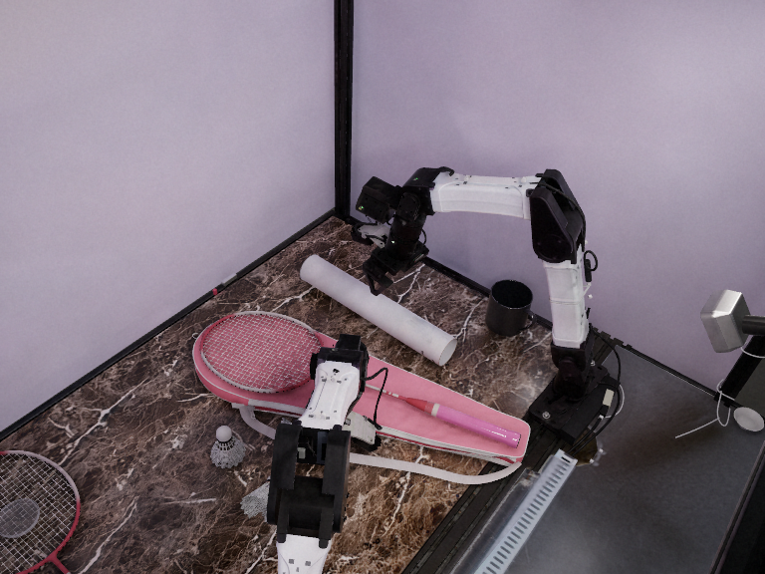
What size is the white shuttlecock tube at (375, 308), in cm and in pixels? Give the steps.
Real span ≈ 39.2 cm
Edge pixels: (302, 265), (452, 354)
Span in the image = √((452 − 302)² + (354 − 265)²) = 174 px
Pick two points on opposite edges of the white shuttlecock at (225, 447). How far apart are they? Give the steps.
Real span ≈ 5.9 cm
Edge pixels: (214, 444), (245, 452)
Span in the image = √((245 − 214)² + (452 − 444)²) = 32 px
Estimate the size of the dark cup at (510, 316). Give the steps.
Real span ≈ 12.3 cm
Edge pixels: (507, 336), (517, 281)
Span in the image = √((517 − 507)² + (336 − 281)²) = 56 px
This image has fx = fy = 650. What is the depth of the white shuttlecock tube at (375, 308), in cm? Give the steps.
Depth = focal length × real span ÷ span in the image = 650 × 39.2 ÷ 174 = 146.4 cm
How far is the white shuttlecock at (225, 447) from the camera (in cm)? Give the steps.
Depth = focal length × real span ÷ span in the image = 650 × 5.9 ÷ 32 = 119.8 cm
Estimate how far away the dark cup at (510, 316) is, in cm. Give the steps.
Depth = focal length × real span ÷ span in the image = 650 × 12.3 ÷ 56 = 142.8 cm
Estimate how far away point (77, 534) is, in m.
1.063
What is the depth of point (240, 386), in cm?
124.2
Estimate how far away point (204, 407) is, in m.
1.255
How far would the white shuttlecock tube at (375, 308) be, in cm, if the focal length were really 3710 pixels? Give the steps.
Depth = focal length × real span ÷ span in the image = 3710 × 39.2 ÷ 174 = 835.8 cm
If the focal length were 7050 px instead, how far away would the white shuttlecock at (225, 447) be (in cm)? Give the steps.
Depth = focal length × real span ÷ span in the image = 7050 × 5.9 ÷ 32 = 1299.8 cm
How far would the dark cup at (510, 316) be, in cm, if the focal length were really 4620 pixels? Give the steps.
Depth = focal length × real span ÷ span in the image = 4620 × 12.3 ÷ 56 = 1014.8 cm
